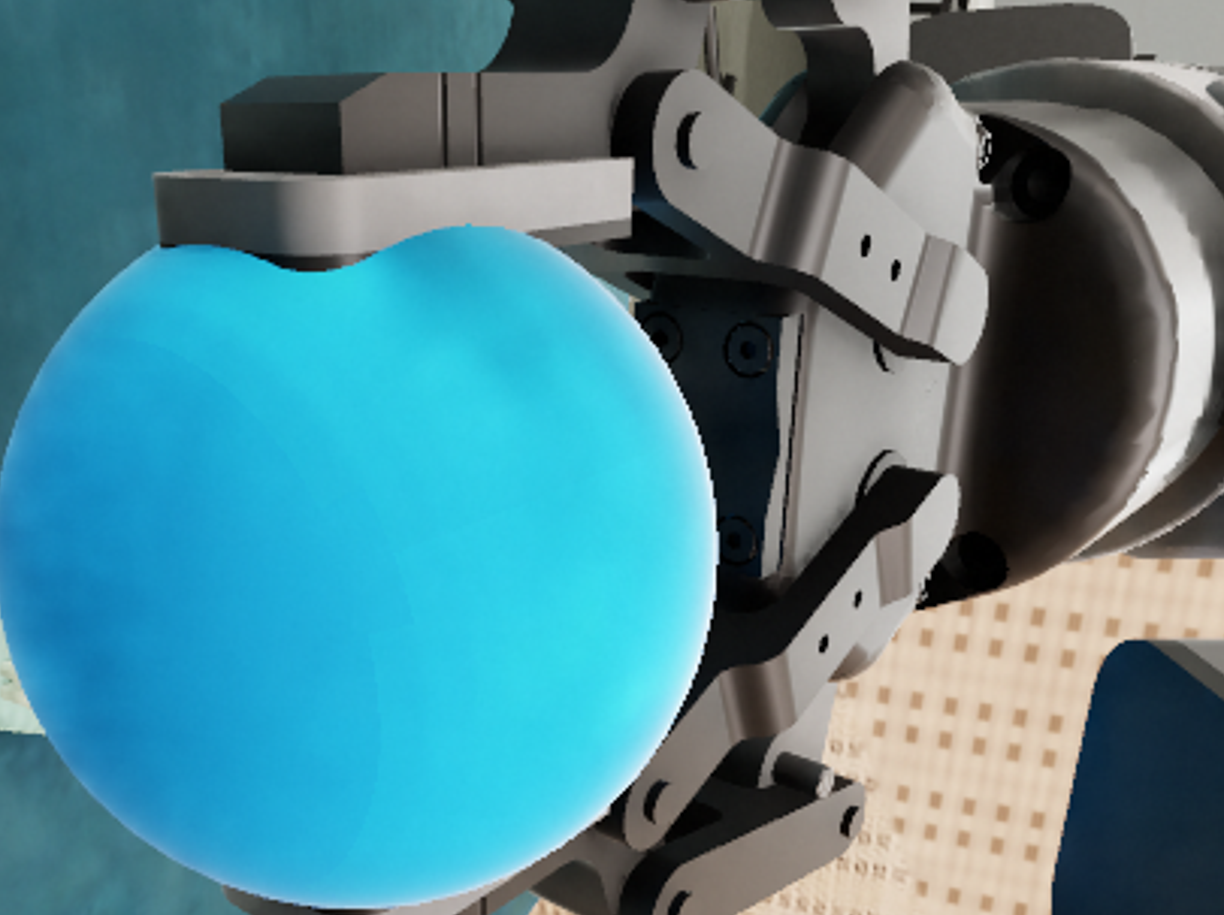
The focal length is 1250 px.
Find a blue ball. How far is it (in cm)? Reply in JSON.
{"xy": [494, 548], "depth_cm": 8.4}
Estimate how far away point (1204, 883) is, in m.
0.06
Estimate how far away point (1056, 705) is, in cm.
71.6
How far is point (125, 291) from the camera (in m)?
0.10
